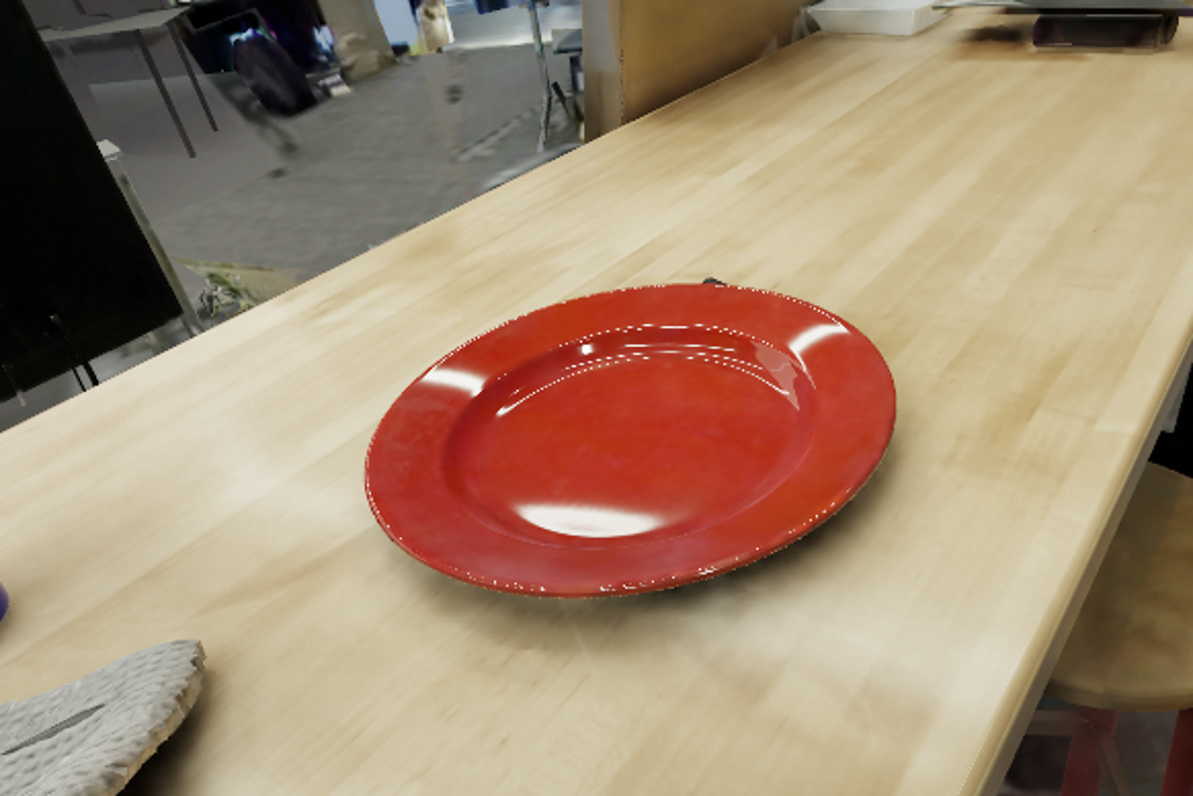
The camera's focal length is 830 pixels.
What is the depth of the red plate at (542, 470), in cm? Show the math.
True size ≈ 25.0 cm
Edge pixels: (365, 485), (895, 397)
Size in pixels = √((895 − 365)² + (485 − 397)²) = 537 px
Distance = focal length × true size / size in pixels = 830 × 25.0 / 537 = 38.6 cm
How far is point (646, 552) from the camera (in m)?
0.332
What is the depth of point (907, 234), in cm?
58.4
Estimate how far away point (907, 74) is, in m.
0.924
